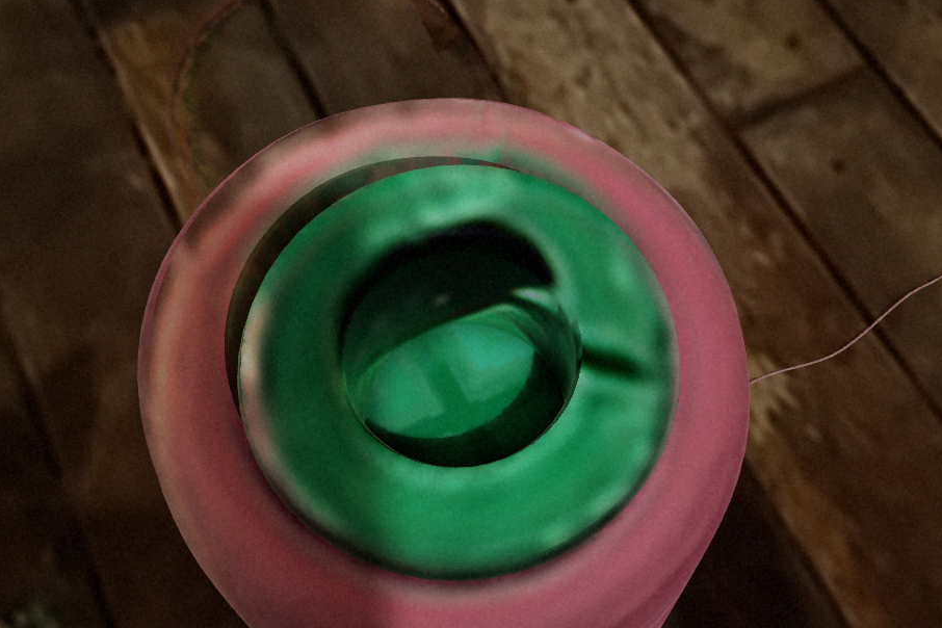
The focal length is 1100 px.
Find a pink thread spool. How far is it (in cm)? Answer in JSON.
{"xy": [454, 282], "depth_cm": 8.5}
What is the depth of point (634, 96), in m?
0.224
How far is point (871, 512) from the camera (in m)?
0.187
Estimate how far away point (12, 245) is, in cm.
21.0
